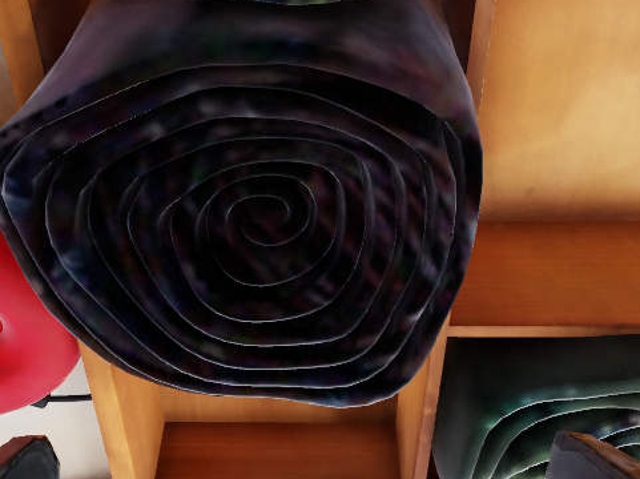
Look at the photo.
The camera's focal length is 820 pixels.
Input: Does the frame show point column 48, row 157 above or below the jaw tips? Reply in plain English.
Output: Point column 48, row 157 appears above the jaw tips in the frame.
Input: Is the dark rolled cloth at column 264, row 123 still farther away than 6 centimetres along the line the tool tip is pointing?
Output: no
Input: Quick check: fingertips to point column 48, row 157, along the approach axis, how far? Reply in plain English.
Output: Along the tool axis, point column 48, row 157 sits beyond the tool tip by 3.4 centimetres.
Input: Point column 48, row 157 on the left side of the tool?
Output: yes
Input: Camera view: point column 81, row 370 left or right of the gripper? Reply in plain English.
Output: To bring the tool in line with point column 81, row 370, nudge it left.
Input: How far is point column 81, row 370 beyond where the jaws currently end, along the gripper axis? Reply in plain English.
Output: The approach depth from the fingertips to point column 81, row 370 is about 9.6 centimetres.
